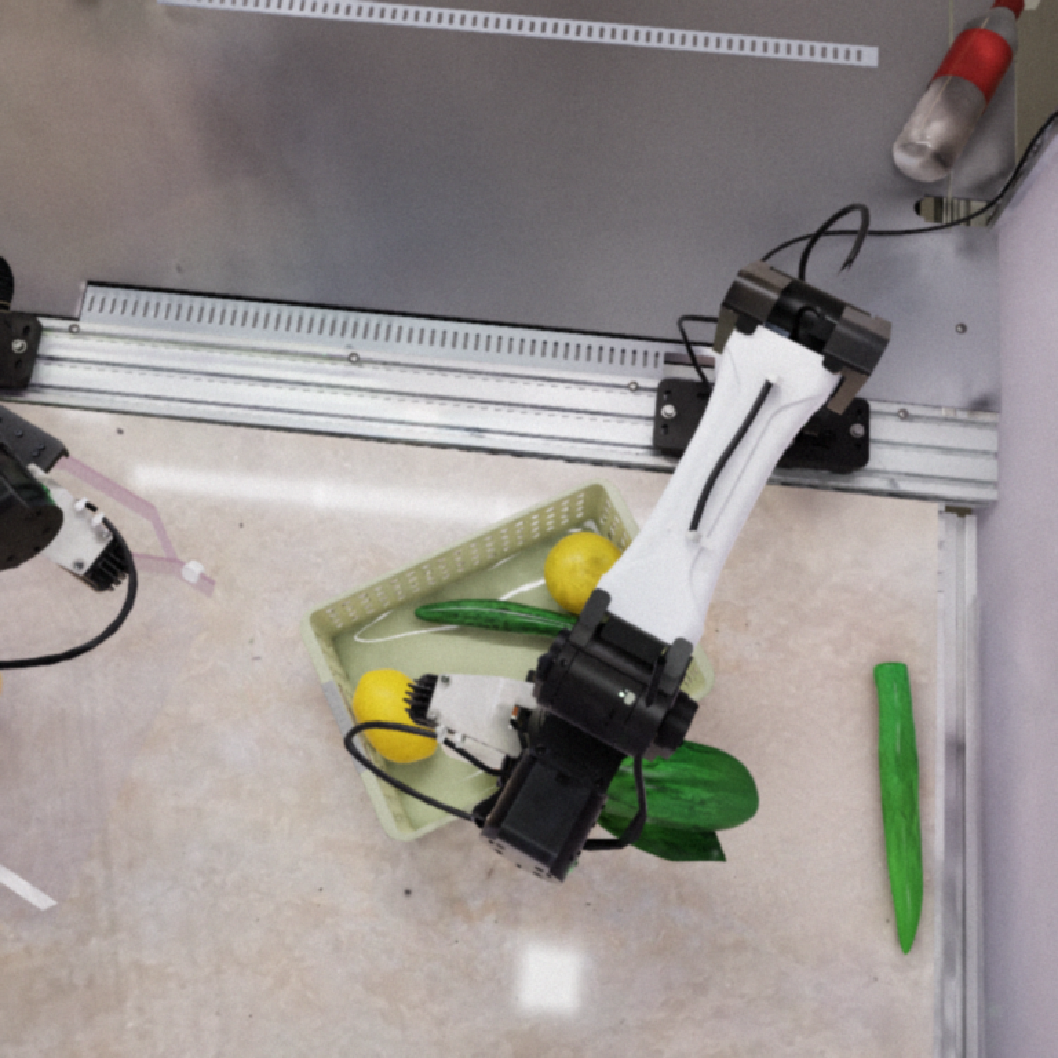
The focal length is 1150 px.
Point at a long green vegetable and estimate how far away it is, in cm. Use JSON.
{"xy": [903, 834], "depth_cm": 97.1}
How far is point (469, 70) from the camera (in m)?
1.23
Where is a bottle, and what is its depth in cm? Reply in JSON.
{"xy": [976, 75], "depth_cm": 114.5}
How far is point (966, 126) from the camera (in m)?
1.14
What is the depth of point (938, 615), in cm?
106.7
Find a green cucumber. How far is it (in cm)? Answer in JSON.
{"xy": [496, 612], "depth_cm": 101.2}
